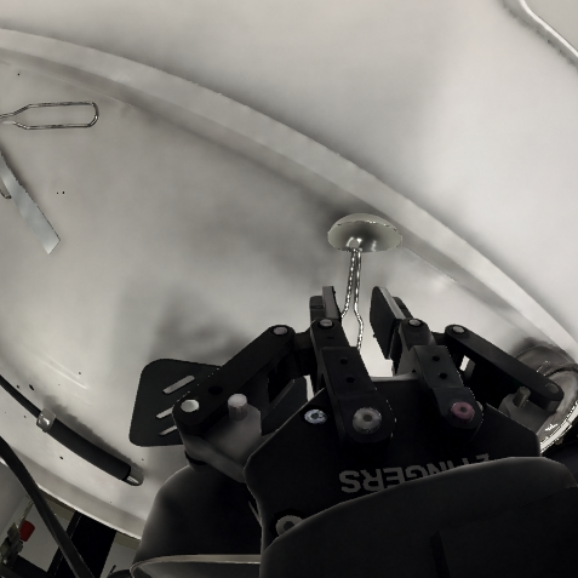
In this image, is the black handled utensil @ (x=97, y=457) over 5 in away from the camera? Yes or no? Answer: Yes.
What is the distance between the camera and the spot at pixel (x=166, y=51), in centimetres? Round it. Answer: ~13 cm.
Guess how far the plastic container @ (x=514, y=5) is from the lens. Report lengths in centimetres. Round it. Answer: ~11 cm.
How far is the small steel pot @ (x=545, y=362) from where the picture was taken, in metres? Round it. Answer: ~0.16 m.
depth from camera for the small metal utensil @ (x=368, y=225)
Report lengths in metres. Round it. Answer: ~0.16 m.
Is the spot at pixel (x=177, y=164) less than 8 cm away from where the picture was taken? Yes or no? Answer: No.
